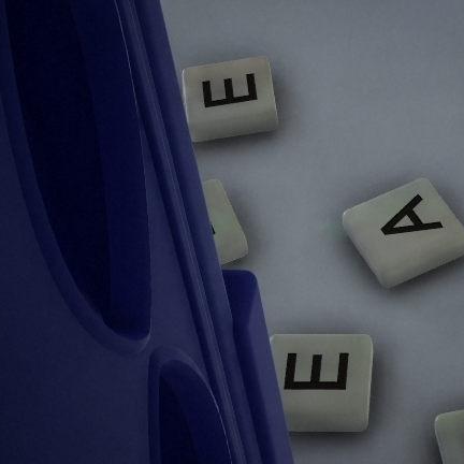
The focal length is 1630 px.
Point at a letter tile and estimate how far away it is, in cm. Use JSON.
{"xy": [397, 217], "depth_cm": 31.1}
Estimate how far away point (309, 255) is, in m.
0.314
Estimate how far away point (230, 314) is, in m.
0.186
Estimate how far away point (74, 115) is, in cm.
15.6
